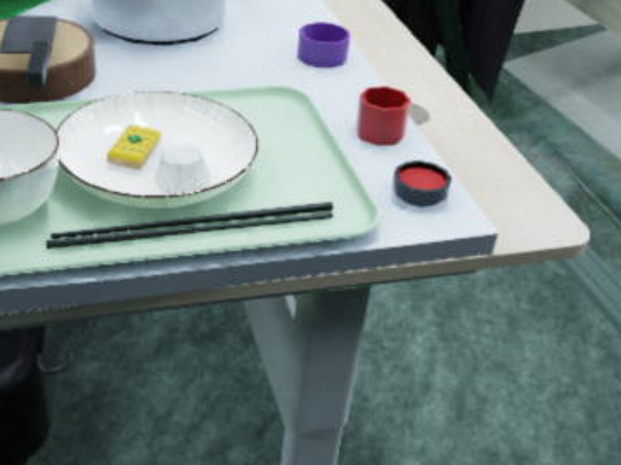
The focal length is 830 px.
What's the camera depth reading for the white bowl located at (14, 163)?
0.697 metres

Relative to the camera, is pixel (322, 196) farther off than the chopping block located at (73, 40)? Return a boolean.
false

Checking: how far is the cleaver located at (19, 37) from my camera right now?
0.870 metres

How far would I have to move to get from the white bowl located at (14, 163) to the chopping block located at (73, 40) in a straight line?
0.232 metres

